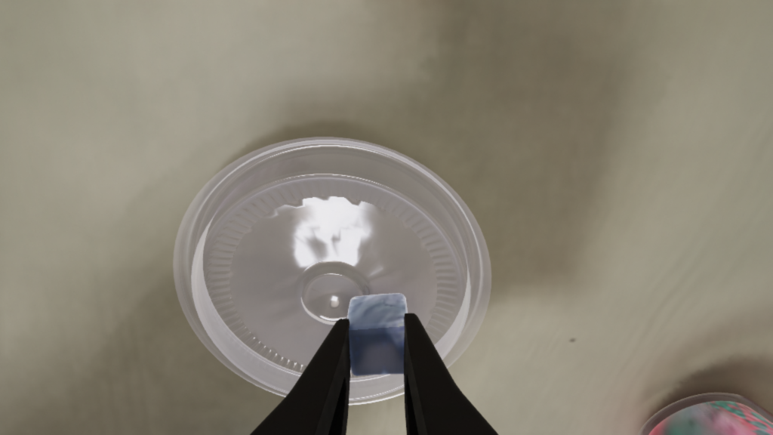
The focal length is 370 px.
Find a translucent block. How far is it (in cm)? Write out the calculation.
Location: (386, 313)
Endpoints: (376, 294), (379, 374)
Size in the image = sqrt((379 - 376)^2 + (374 - 294)^2) = 80 px
Real size: about 2.3 cm
Depth = focal length * real size / size in the image = 370 * 2.3 / 80 = 10.6 cm
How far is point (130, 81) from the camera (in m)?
0.105
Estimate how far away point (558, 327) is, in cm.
14.1
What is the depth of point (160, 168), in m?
0.115
